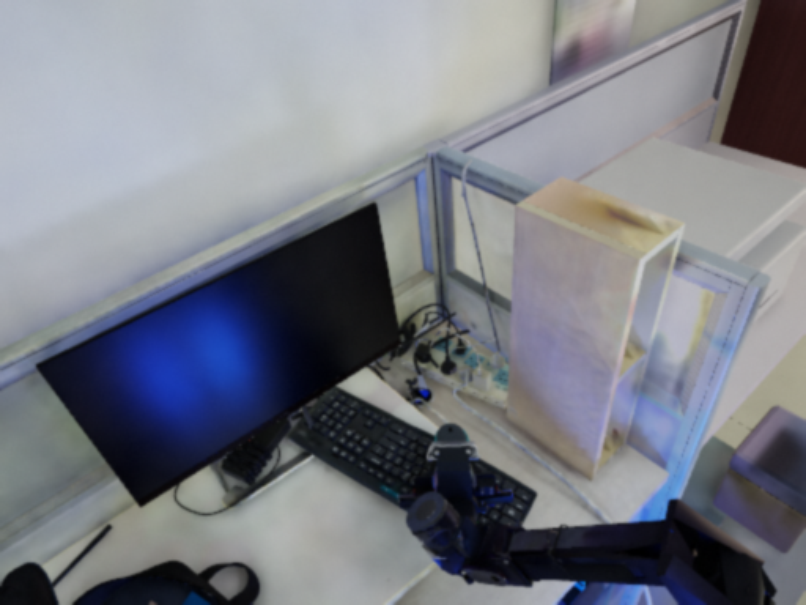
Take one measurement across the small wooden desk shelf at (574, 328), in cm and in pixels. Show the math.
Physical size ≈ 22.8 cm
Edge pixels: (511, 311), (651, 349)
Size in pixels = √((651 - 511)² + (349 - 311)²) = 145 px
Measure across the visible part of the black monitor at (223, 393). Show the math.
Physical size ≈ 54.3 cm
Edge pixels: (99, 453), (395, 311)
Size in pixels = √((395 - 99)² + (453 - 311)²) = 328 px
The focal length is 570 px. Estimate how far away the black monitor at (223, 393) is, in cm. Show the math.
Depth = focal length · physical size / size in pixels = 570 · 54.3 / 328 = 94.4 cm
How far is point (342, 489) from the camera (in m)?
1.02
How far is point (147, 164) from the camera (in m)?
0.83
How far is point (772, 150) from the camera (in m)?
2.03
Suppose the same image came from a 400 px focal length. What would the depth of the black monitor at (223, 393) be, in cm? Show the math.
Depth = focal length · physical size / size in pixels = 400 · 54.3 / 328 = 66.2 cm
